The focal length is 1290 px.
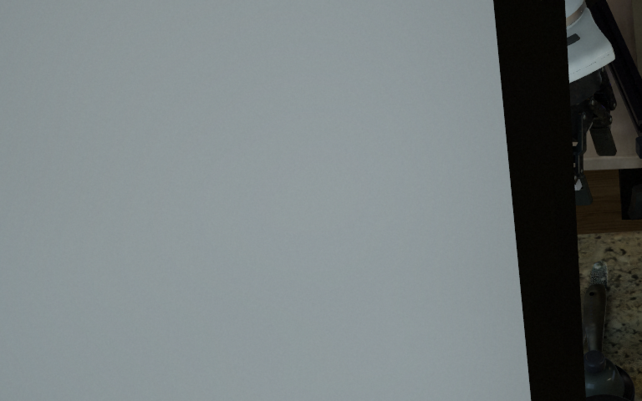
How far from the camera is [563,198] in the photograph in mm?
621

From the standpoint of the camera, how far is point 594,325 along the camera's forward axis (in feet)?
4.85

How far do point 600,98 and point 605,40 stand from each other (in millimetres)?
190

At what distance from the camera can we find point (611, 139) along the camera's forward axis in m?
1.41

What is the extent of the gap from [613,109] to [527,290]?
0.79m

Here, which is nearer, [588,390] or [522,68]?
[522,68]

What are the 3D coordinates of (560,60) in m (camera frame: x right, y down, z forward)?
(0.105, -0.062, 0.569)

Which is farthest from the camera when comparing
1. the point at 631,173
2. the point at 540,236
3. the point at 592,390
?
the point at 631,173

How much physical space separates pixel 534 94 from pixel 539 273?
0.11m

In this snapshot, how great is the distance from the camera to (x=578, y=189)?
1351 mm

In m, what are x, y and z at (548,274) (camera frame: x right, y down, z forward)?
(0.115, 0.037, 0.655)

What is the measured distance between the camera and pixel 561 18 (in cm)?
55.5

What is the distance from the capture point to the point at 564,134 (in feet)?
1.96

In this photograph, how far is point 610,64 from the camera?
1.94 meters

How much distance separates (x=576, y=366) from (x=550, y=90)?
0.608 ft

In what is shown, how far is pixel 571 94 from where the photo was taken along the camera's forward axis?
4.282ft

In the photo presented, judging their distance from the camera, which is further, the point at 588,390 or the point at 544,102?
the point at 588,390

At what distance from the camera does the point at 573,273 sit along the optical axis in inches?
25.72

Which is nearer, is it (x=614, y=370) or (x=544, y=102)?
(x=544, y=102)

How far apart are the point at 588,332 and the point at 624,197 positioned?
0.88 m

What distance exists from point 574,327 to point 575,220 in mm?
75

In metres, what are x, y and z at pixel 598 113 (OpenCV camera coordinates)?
(0.294, -0.092, 1.370)

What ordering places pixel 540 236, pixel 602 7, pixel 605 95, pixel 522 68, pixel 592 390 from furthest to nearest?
pixel 602 7
pixel 605 95
pixel 592 390
pixel 540 236
pixel 522 68
